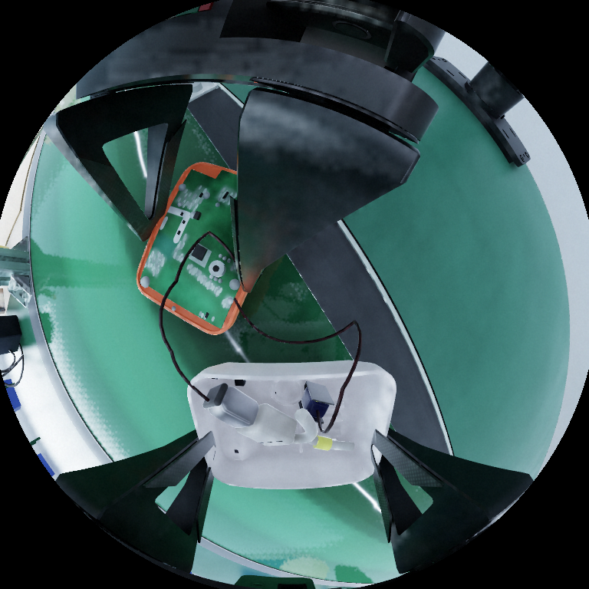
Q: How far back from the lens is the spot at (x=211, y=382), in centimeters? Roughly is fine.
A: 8 cm.
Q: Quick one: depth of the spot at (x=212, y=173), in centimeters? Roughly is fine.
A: 9 cm.
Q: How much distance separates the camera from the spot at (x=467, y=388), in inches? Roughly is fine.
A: 5 in.
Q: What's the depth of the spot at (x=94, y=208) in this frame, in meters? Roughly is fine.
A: 0.13 m.
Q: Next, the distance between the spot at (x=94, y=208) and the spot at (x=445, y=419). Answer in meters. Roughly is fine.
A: 0.38 m.
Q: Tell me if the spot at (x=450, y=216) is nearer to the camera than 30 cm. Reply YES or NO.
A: YES.
